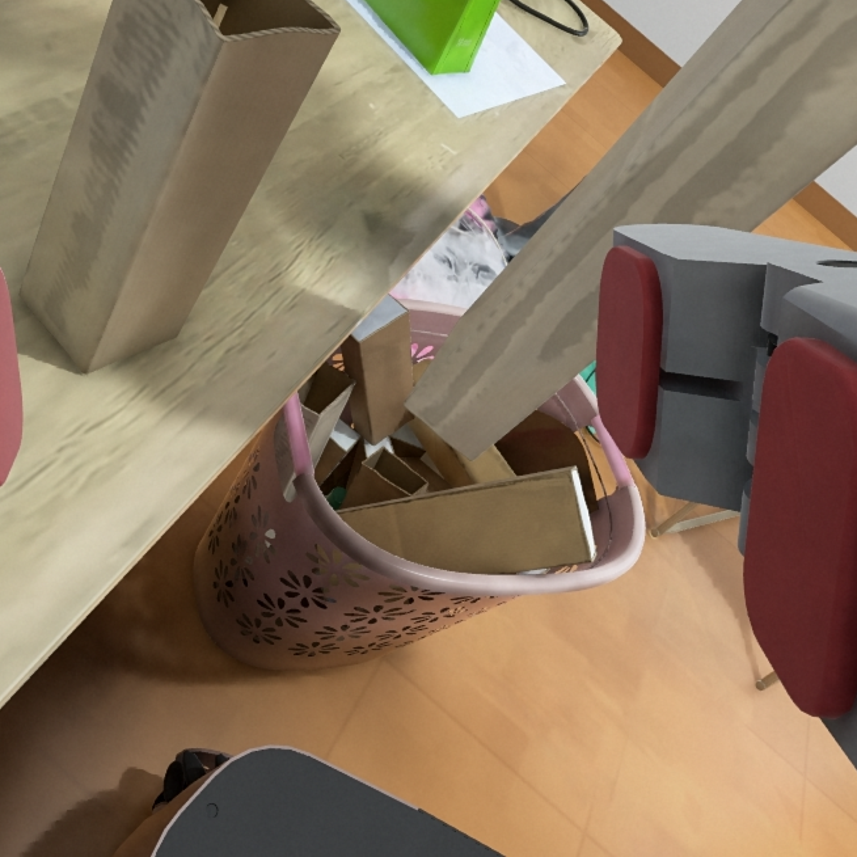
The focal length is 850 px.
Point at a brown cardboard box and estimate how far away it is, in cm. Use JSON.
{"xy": [180, 194], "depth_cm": 32.4}
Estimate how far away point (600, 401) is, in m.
0.15
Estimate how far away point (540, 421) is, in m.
1.17
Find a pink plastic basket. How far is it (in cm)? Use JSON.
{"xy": [330, 533], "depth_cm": 80.9}
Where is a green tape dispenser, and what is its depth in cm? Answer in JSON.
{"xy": [448, 15], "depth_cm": 70.5}
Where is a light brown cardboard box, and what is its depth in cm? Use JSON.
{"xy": [779, 101], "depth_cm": 28.6}
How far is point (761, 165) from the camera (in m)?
0.30
